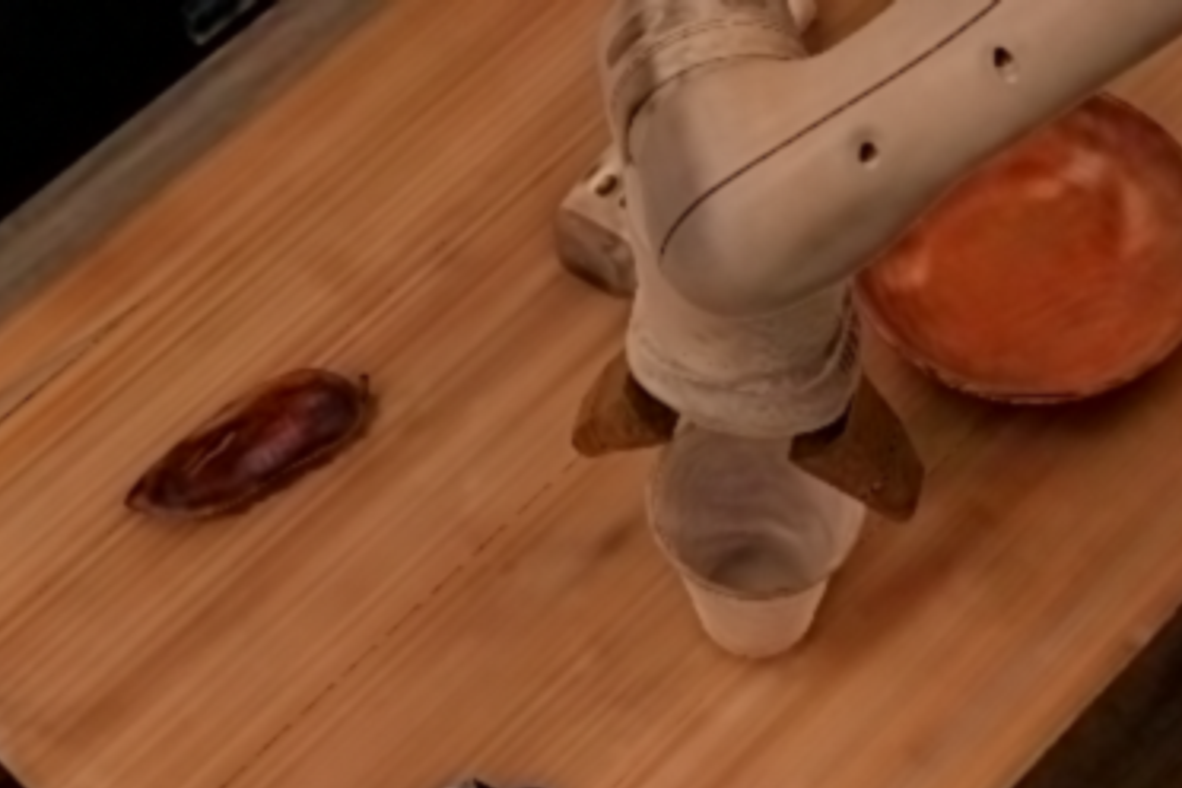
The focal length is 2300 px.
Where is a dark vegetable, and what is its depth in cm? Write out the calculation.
Pixel: (316, 401)
Endpoints: (133, 508), (366, 375)
Apparent span = sqrt((366 - 133)**2 + (508 - 375)**2) = 268 px
Real span ~ 14.5 cm
Depth = focal length * real span / apparent span = 2300 * 14.5 / 268 = 124.4 cm
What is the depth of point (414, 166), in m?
1.345
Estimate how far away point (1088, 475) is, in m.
1.254
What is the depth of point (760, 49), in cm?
80.3
